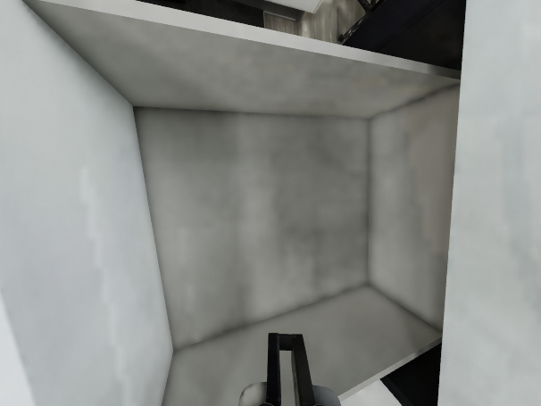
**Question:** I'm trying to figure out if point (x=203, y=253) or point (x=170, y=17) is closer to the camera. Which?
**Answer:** point (x=170, y=17)

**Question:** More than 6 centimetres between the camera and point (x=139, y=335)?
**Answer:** Yes

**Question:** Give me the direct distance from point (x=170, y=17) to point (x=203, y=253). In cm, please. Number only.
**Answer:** 20.7

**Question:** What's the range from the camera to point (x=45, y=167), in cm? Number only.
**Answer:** 7.7

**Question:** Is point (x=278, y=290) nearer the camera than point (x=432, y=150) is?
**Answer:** No

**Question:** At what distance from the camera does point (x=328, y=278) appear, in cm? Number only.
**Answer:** 28.6

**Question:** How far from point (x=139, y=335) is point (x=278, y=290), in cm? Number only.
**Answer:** 16.6

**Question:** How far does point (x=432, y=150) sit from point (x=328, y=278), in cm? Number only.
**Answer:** 22.6

